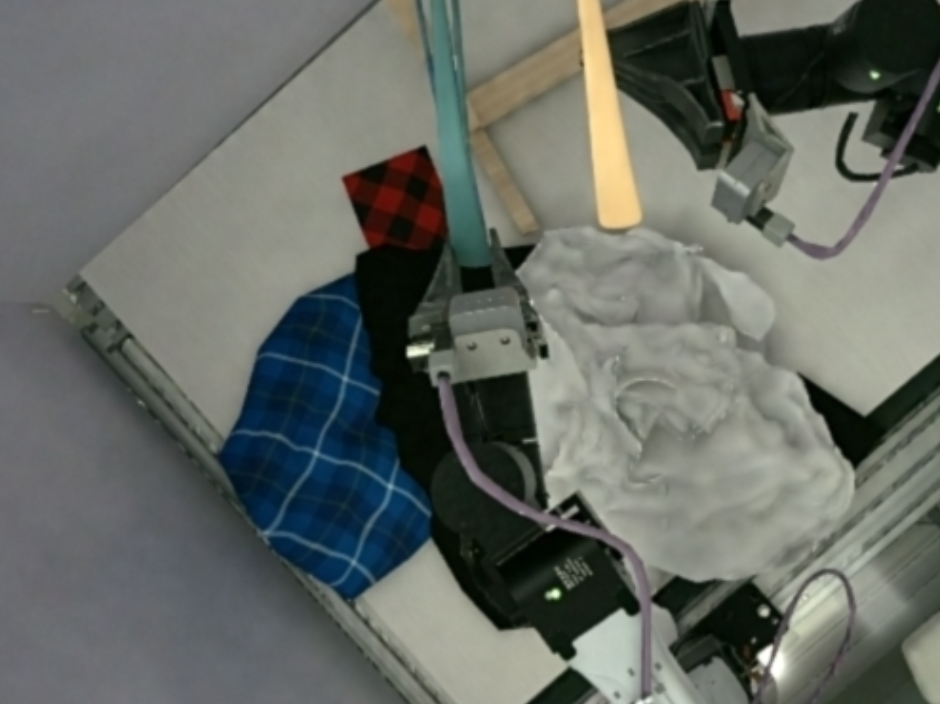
How wide should I open the fingers to get around the blue plaid cloth located at (330, 529), in meters? Just the number.

0.184

The teal hanger located at (453, 189) and the blue plaid cloth located at (330, 529): distance, in meters? Just the number.

0.540

Roughly how long would you say the blue plaid cloth located at (330, 529) is, in meters? Just the number.

0.311

Which is nearer in depth, the light orange hanger located at (623, 200) or the blue plaid cloth located at (330, 529)?

light orange hanger

Guess how far the teal hanger located at (453, 189) is from the lens. Use meters. Just the number.

0.709

